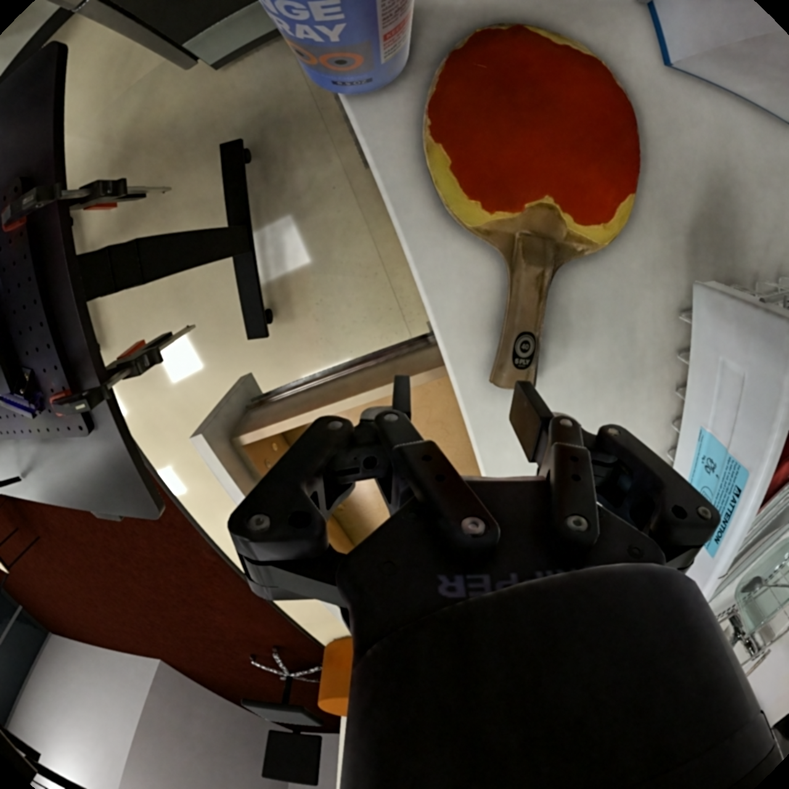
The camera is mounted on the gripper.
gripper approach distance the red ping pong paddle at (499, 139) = 7.0 cm
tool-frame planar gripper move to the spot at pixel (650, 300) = right 16.3 cm; up 3.9 cm
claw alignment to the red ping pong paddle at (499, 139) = right 2.9 cm; up 13.4 cm
